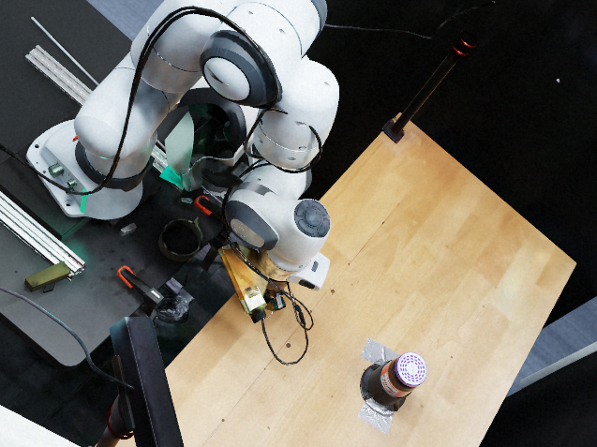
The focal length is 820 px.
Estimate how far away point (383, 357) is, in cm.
172.4
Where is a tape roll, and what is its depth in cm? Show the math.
Position in the image: (161, 243)
Edge pixels: (158, 243), (202, 236)
Apparent size = √((202 − 158)² + (243 − 236)²) = 45 px
True size ≈ 8.7 cm
Distance from the camera = focal length × true size ÷ apparent size = 820 × 8.7 ÷ 45 = 158.5 cm
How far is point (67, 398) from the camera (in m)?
2.14
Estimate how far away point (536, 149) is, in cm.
199.2
